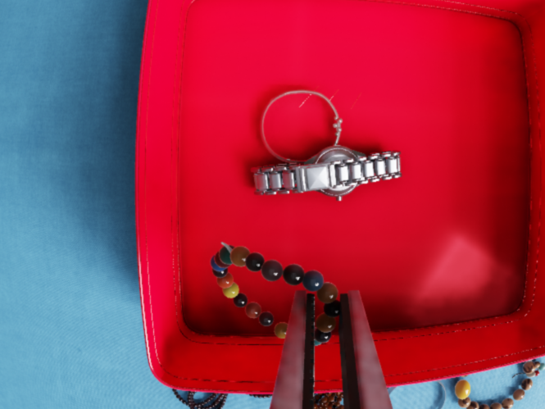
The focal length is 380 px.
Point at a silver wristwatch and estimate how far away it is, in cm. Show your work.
Location: (342, 162)
Endpoints: (254, 172), (401, 172)
Span in pixels = 401 − 254 = 147 px
Physical span ≈ 9.1 cm
Depth = focal length × physical span / span in pixels = 380 × 9.1 / 147 = 23.5 cm
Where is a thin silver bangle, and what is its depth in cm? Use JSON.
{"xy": [269, 148], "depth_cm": 22.8}
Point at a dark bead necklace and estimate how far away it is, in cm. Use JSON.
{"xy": [188, 403], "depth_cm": 21.8}
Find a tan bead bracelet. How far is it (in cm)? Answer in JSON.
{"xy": [464, 398], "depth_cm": 23.4}
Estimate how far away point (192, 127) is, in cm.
23.1
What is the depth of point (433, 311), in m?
0.24
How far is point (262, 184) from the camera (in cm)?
22.2
